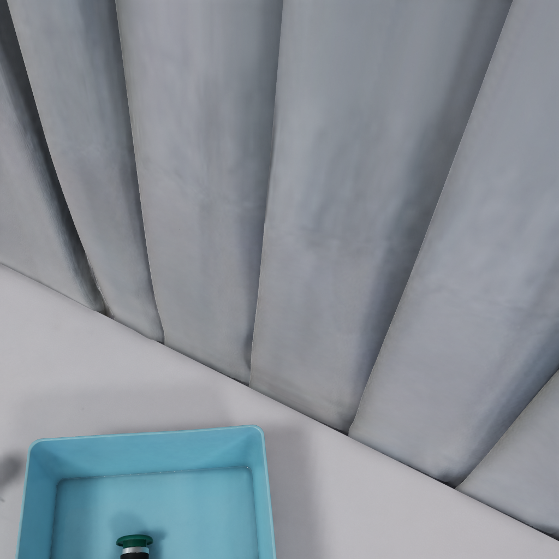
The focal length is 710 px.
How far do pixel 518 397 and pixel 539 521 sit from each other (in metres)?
0.218

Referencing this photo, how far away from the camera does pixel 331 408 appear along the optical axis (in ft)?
2.695

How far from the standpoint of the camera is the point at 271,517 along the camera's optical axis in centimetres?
68.1

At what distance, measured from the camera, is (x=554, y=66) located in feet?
1.269

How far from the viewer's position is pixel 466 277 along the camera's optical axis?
21.26 inches

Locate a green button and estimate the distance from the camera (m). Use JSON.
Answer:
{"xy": [141, 542], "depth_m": 0.729}

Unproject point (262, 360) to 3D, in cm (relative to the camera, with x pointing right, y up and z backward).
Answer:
(-1.8, -8.9, -78.9)

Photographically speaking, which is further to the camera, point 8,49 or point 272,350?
point 272,350

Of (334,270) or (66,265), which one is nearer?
(334,270)

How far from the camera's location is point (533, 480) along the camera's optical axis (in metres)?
0.702

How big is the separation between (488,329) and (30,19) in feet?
1.387

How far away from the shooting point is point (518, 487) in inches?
28.88

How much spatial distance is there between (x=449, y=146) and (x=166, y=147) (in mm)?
226

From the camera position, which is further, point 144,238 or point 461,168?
point 144,238

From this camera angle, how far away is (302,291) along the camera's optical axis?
2.121 ft

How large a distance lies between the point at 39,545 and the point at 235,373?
0.294 m

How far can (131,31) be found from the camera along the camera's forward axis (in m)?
0.497

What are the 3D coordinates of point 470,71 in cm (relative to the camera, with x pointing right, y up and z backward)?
(11.7, 12.8, -43.7)
